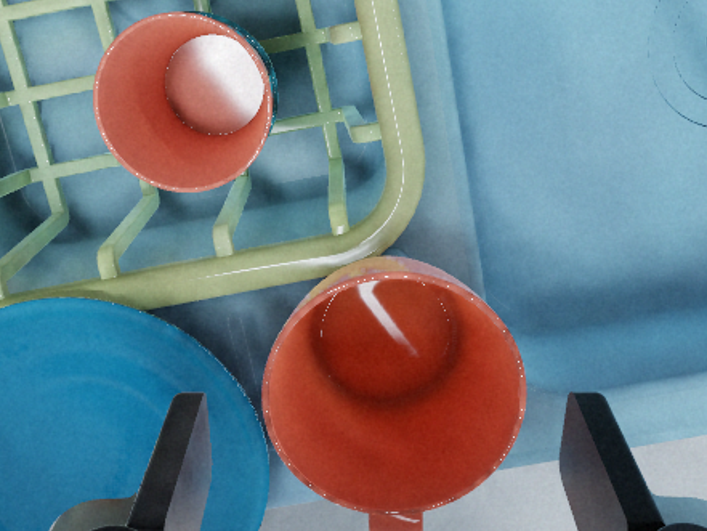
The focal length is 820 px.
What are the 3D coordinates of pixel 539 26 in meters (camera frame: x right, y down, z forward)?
(0.059, -0.075, 0.258)

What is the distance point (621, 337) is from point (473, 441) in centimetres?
8.9

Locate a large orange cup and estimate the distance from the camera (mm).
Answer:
(406, 364), 220 mm

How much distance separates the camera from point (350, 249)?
0.209 m

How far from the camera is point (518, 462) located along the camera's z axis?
0.236 m

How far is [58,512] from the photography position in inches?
9.11

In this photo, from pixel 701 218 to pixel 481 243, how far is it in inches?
2.92

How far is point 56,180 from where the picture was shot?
26.5 centimetres

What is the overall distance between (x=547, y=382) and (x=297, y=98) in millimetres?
117

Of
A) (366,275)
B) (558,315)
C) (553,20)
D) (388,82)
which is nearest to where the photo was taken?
(366,275)

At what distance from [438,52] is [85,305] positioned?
10.9 cm

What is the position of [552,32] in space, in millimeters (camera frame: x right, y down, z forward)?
(63, -74, 259)

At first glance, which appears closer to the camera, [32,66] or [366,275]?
[366,275]

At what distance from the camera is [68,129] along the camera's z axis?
0.265m

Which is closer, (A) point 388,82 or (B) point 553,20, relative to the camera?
(A) point 388,82

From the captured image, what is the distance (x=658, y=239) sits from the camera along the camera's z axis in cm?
27.7

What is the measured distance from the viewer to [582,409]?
0.152 m

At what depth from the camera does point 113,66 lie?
0.624 feet
